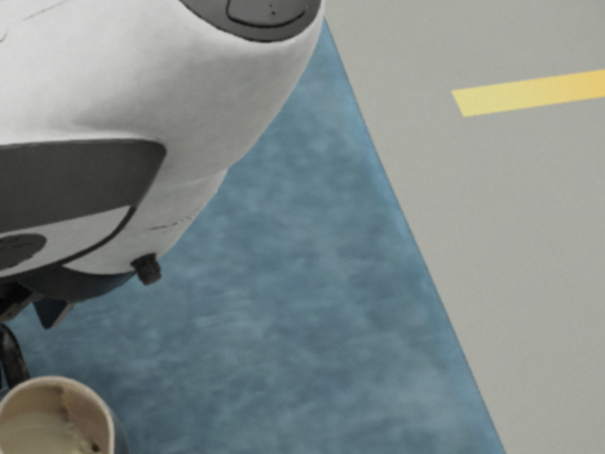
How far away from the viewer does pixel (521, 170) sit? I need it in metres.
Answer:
approximately 1.97 m
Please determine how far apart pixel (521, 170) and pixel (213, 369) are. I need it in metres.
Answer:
approximately 1.15 m
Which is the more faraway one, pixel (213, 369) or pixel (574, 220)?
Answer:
pixel (574, 220)
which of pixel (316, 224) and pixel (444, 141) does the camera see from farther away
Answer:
pixel (444, 141)
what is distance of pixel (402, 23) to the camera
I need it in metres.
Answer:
approximately 2.05 m
